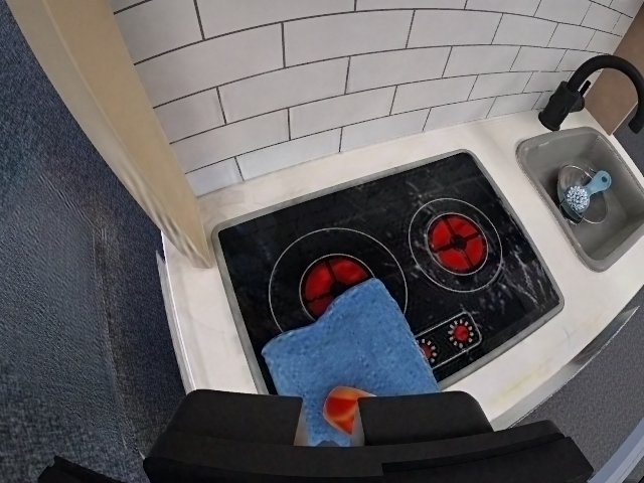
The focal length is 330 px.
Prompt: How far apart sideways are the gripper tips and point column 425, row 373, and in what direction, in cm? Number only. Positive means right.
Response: 6.9

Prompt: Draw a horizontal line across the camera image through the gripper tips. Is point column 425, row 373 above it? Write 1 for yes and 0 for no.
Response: 1

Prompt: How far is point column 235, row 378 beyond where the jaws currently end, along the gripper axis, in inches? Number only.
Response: 3.1

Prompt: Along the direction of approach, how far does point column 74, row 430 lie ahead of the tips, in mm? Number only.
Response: 44

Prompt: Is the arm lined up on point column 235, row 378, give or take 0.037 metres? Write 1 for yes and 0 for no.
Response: 0

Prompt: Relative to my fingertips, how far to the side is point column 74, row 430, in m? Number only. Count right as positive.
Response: -0.232

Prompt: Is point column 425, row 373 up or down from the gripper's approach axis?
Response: down

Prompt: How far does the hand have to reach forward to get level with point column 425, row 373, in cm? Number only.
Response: 7.7

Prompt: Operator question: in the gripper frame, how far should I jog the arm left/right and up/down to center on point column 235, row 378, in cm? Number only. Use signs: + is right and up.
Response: [-6.8, -2.3]

